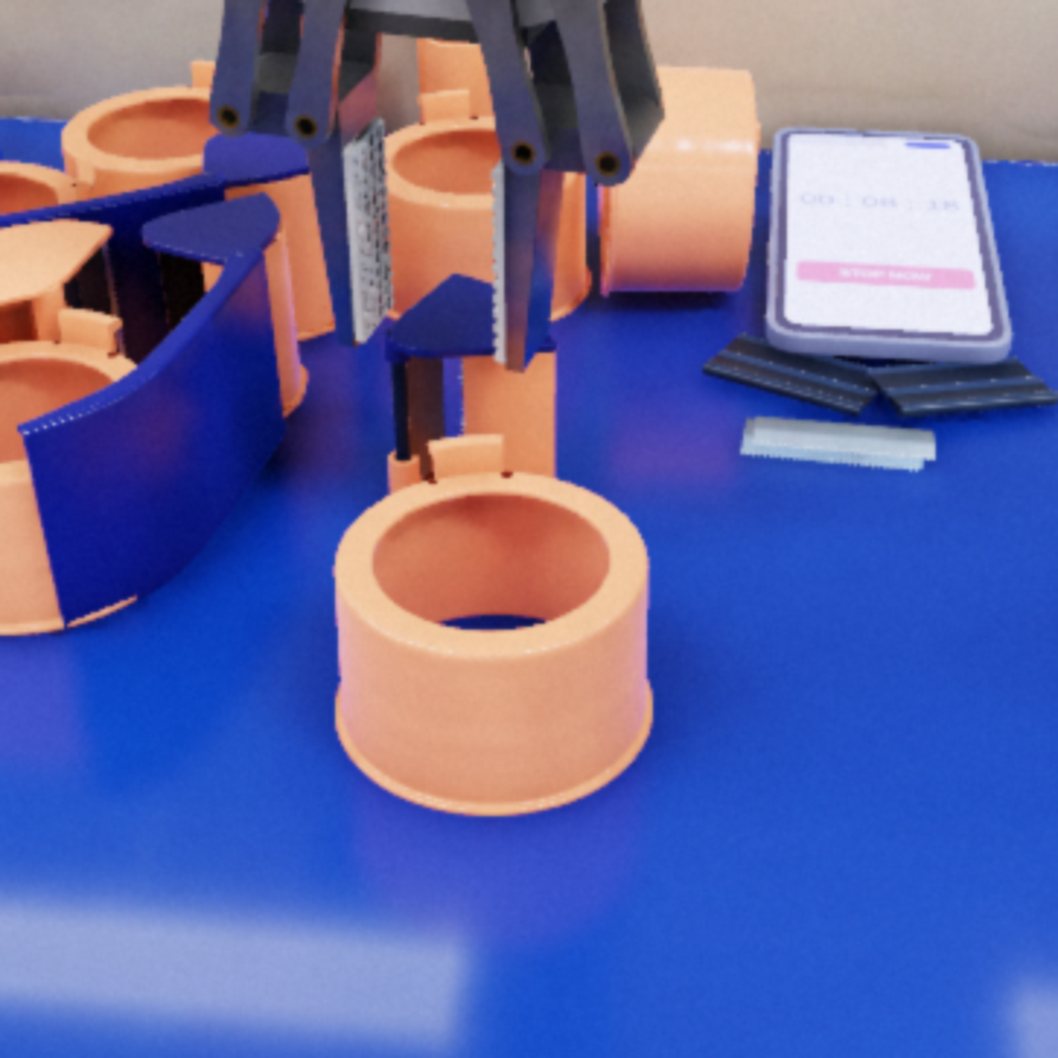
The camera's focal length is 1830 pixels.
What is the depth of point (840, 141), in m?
0.729
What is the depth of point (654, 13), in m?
0.724
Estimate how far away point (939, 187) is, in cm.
69.4
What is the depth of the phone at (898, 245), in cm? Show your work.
True size ≈ 8.0 cm
Edge pixels: (769, 240), (996, 249)
Apparent size = √((996 - 769)² + (249 - 240)²) = 227 px
Depth = focal length · true size / apparent size = 1830 · 8.0 / 227 = 64.5 cm
